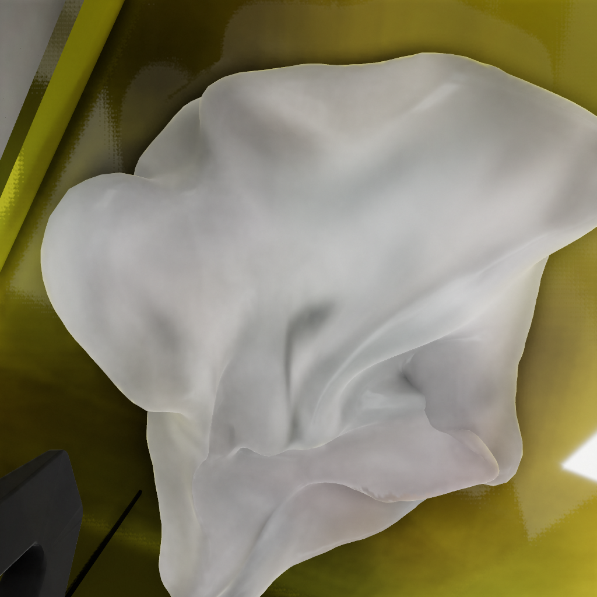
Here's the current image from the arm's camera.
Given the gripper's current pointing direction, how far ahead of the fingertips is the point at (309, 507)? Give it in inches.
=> About 1.0 inches along the axis.
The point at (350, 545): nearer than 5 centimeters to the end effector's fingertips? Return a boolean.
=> false
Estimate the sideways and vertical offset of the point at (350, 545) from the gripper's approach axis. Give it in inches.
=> It's 0.2 inches right and 2.5 inches down.
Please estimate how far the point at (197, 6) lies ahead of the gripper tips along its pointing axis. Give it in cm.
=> 2.3 centimeters or so.
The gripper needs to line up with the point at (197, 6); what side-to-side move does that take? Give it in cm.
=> 2.3 centimeters left, roughly.
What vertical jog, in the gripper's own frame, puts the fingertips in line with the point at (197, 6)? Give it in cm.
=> Move the gripper 6.7 centimeters up.
